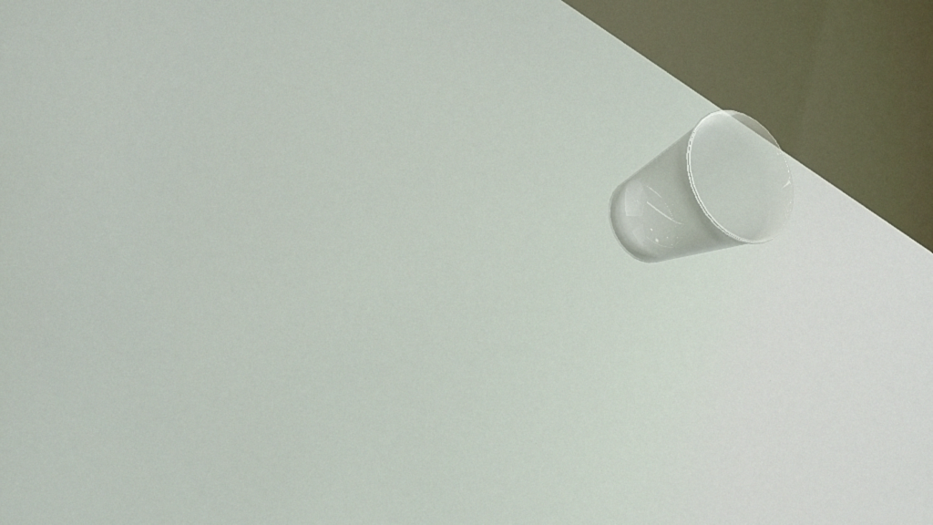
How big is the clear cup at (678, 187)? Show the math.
Real span ~ 12.8 cm
Endpoints: (609, 200), (789, 167)
Span in pixels = sqrt((789 - 609)**2 + (200 - 167)**2) = 183 px
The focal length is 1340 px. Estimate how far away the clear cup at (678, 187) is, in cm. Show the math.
Depth = focal length * real span / span in pixels = 1340 * 12.8 / 183 = 93.7 cm
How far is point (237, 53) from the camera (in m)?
0.848
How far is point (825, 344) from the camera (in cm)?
105.9
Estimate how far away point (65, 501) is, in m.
0.720
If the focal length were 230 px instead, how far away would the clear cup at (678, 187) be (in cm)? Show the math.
Depth = focal length * real span / span in pixels = 230 * 12.8 / 183 = 16.1 cm
